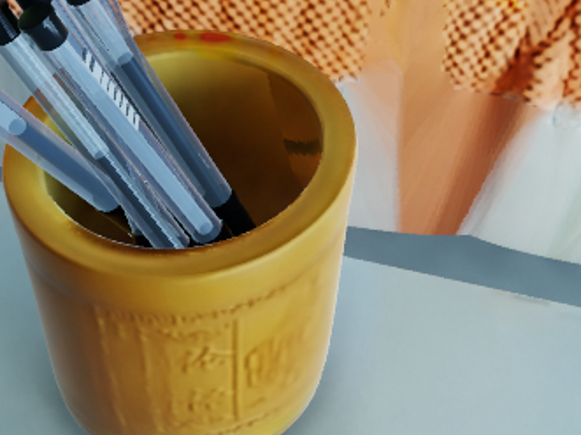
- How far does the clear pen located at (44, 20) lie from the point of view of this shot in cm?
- From the viewpoint of this photo, the clear pen located at (44, 20) is 24.4 centimetres away.
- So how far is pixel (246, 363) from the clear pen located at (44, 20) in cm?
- Going straight from pixel (246, 363) to the clear pen located at (44, 20) covers 11.3 centimetres.
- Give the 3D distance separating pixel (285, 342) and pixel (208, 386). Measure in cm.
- Pixel (285, 342) and pixel (208, 386) are 2.6 centimetres apart.
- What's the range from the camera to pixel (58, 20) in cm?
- From the lens, pixel (58, 20) is about 24.8 centimetres away.
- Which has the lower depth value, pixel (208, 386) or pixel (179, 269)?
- Of the two, pixel (208, 386) and pixel (179, 269), the one nearest the camera is pixel (179, 269).
